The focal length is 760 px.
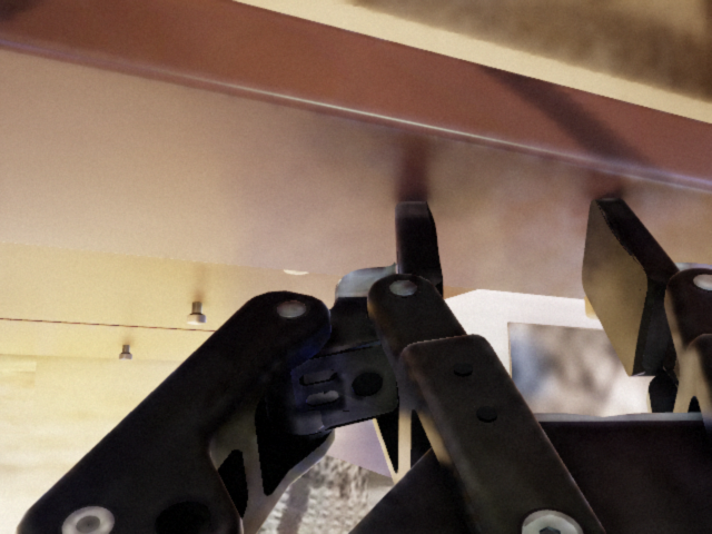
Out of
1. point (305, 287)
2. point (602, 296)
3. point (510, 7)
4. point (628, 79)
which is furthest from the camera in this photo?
point (305, 287)

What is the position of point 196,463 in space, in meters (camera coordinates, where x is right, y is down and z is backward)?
(-0.019, 0.023, -0.088)

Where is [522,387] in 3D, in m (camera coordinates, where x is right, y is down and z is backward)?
(0.288, 0.209, -1.317)

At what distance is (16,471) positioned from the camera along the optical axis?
37.34 inches

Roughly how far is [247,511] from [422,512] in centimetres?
3.4

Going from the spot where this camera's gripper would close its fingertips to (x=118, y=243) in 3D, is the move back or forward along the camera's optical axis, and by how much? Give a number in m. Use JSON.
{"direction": "forward", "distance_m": 0.026}

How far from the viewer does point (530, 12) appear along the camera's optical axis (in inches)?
11.14

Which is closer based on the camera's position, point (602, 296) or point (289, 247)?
point (602, 296)

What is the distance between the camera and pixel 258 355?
4.26 inches

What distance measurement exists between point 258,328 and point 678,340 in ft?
0.205

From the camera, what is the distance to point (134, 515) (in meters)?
0.082

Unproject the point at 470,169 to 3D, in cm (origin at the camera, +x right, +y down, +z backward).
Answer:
(2.2, -1.8, -14.4)

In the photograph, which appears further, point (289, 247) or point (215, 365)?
point (289, 247)

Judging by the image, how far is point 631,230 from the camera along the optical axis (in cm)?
14.7

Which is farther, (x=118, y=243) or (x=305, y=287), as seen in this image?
(x=305, y=287)

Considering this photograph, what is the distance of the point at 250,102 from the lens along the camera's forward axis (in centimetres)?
11.5

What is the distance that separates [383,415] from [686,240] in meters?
0.111

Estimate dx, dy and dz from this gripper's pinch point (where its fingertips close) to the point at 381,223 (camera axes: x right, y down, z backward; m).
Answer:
(-0.027, -0.004, -0.010)

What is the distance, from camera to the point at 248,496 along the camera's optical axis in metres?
0.108

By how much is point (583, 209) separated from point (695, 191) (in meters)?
0.023

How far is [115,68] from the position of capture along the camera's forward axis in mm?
105

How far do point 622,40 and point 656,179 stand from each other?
0.575 feet

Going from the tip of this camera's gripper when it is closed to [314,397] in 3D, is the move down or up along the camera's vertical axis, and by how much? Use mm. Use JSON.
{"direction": "down", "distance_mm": 27}

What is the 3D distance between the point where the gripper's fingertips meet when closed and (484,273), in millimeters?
65

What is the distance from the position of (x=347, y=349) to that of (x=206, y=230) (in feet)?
0.246

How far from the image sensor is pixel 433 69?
12.9cm

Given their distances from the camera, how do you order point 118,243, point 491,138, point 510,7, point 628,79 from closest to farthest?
1. point 491,138
2. point 118,243
3. point 510,7
4. point 628,79
